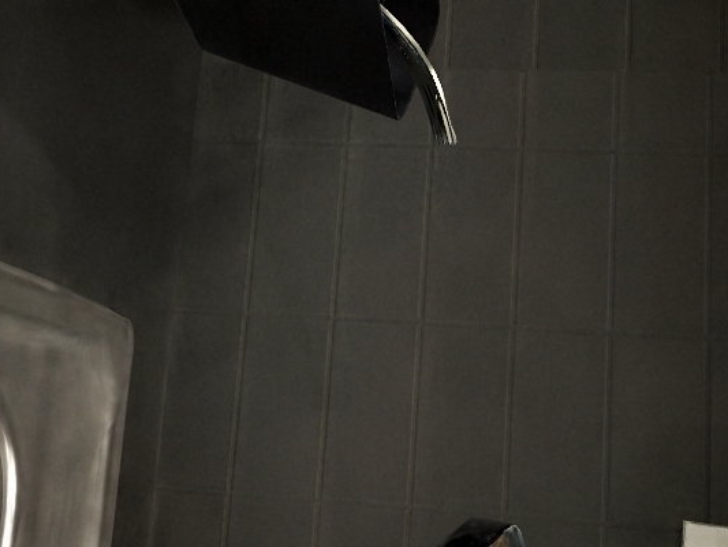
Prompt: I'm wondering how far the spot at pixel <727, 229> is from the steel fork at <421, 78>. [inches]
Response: 8.9

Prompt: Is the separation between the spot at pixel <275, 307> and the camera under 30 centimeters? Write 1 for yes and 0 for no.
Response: 0

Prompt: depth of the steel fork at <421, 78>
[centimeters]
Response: 35.2

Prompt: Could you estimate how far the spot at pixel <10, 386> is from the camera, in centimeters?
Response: 34.5

